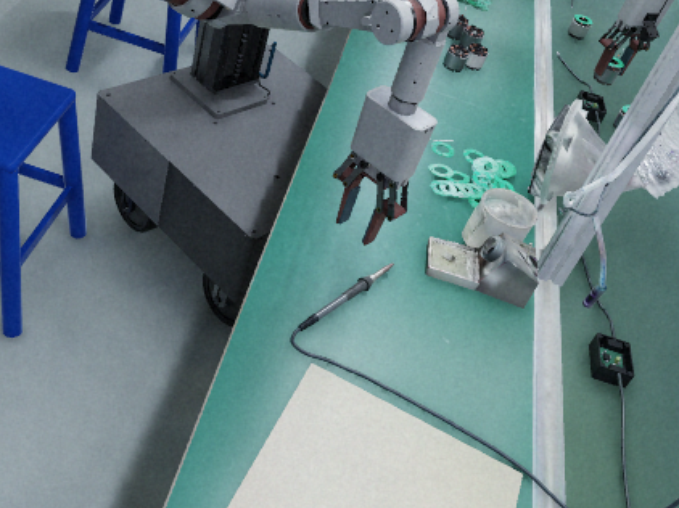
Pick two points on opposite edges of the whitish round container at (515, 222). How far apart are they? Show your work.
Actual size ≈ 8.6 cm
Edge pixels: (474, 209), (525, 237)
Apparent size = sqrt((525 - 474)^2 + (237 - 209)^2) = 58 px
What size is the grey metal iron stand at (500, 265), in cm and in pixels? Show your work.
Actual size ≈ 9.7 cm
Edge pixels: (478, 257), (538, 280)
Apparent size = sqrt((538 - 478)^2 + (280 - 257)^2) = 64 px
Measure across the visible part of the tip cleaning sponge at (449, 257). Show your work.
Actual size ≈ 7.0 cm
Edge pixels: (431, 252), (476, 266)
Apparent size = sqrt((476 - 431)^2 + (266 - 252)^2) = 47 px
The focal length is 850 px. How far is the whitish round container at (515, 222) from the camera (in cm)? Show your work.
Depth = focal length * actual size / apparent size = 850 * 8.6 / 58 = 126.0 cm
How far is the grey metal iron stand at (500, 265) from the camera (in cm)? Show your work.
Depth = focal length * actual size / apparent size = 850 * 9.7 / 64 = 128.8 cm
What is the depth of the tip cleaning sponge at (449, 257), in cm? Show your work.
Depth = focal length * actual size / apparent size = 850 * 7.0 / 47 = 126.6 cm
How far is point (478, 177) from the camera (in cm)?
146.8
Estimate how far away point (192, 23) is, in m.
2.75
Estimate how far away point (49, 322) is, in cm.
195.7
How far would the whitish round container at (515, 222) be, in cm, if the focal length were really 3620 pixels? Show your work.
Depth = focal length * actual size / apparent size = 3620 * 8.6 / 58 = 536.8 cm
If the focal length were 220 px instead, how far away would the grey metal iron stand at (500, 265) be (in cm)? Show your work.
Depth = focal length * actual size / apparent size = 220 * 9.7 / 64 = 33.3 cm
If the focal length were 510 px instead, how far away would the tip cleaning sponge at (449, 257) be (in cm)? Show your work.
Depth = focal length * actual size / apparent size = 510 * 7.0 / 47 = 76.0 cm
